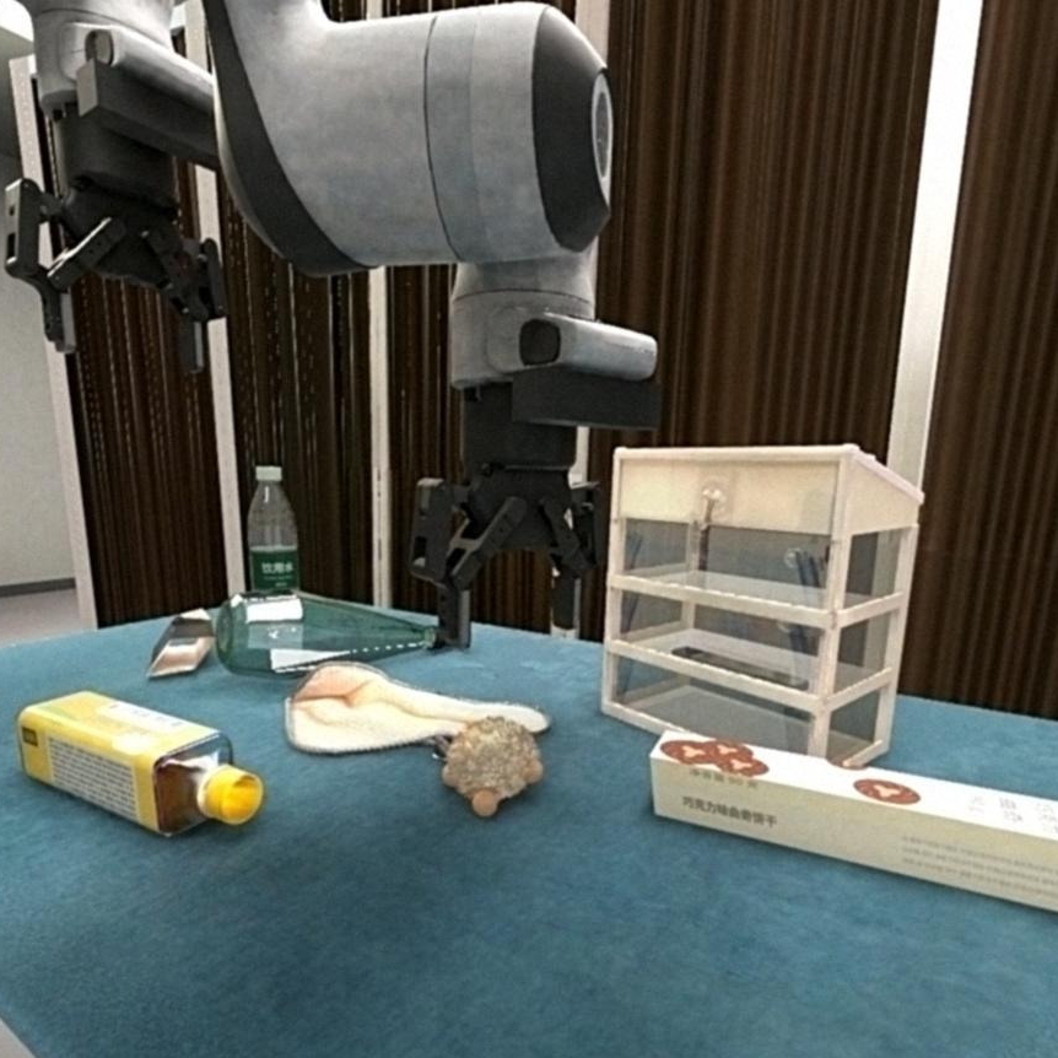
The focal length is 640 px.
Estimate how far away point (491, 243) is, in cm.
30.0
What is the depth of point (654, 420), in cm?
37.4
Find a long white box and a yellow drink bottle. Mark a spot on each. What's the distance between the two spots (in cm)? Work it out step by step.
Long white box: pixel (760, 783), depth ≈ 40.5 cm
Yellow drink bottle: pixel (131, 748), depth ≈ 40.6 cm
Offset in the image plane ≈ 39.8 cm
Depth offset = 40.6 - 40.5 = 0.1 cm
Straight-line distance = √(offset in the image plane² + depth offset²) = √(39.8² + 0.1²) = 39.8 cm
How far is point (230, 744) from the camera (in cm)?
42.8
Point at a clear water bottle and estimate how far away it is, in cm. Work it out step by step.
Location: (278, 552)
Edges: (248, 537), (296, 534)
Apparent size = √((296 - 248)² + (537 - 534)²) = 48 px
Actual size ≈ 6.2 cm
Depth = focal length · actual size / apparent size = 640 · 6.2 / 48 = 82.7 cm
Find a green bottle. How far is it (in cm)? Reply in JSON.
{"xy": [255, 633], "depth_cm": 64.3}
